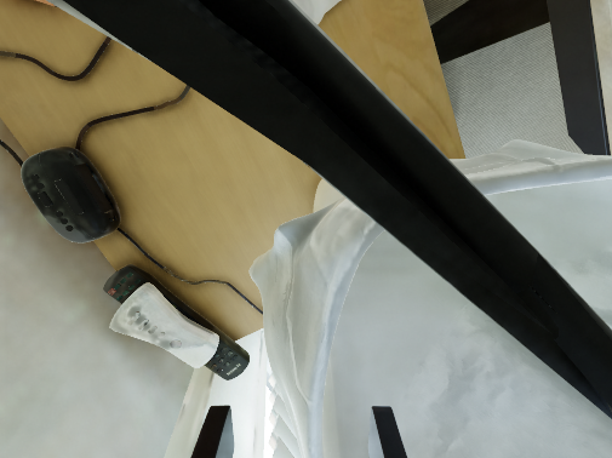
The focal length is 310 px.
Q1. Can you tell how much farther the camera is from pixel (559, 129) than from the black alarm clock at (81, 217)?
A1. Approx. 839 millimetres.

Q2. In this picture, how far from the camera is the black remote control at (120, 287)?
A2. Approx. 381 millimetres.

Q3. Looking at this photo, what's the depth of pixel (104, 433)?
A3. Approx. 331 millimetres.

Q4. How much greater is the camera distance to pixel (578, 150) than to pixel (593, 413)?
A4. Approx. 989 millimetres.

Q5. How far is pixel (120, 189) from where the picture was taken?
A5. Approx. 369 millimetres.

Q6. I want to know how far pixel (153, 141) is from the camera.
A6. Approx. 356 millimetres.

Q7. If you stretched a string from the black alarm clock at (81, 217) straight to the black remote control at (120, 287), how long would it be?
A7. Approx. 98 millimetres.

Q8. Pixel (547, 90): more than 600 millimetres from the lens or not? Write 1 for yes and 0 for no.
A8. 1

